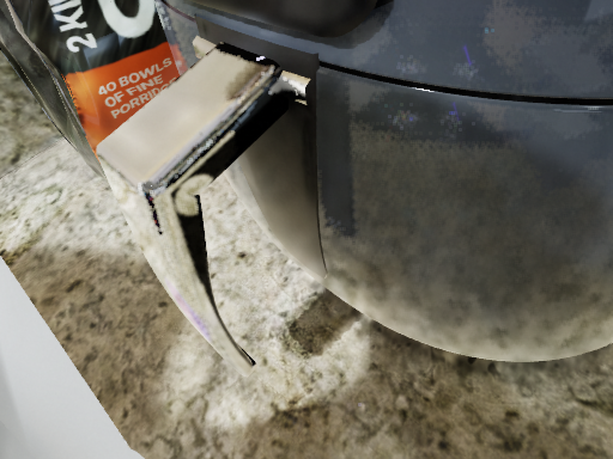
How far is the spot at pixel (417, 214) from where the picture was taken? -> 102 mm.
Between the spot at pixel (417, 214) and the spot at pixel (0, 22), how far is it? -> 344 mm.
What margin of depth does the spot at pixel (341, 265) have over the spot at pixel (520, 77)? -> 82 mm.
Tell me the distance from the viewpoint to the spot at pixel (0, 22). -> 278 mm.
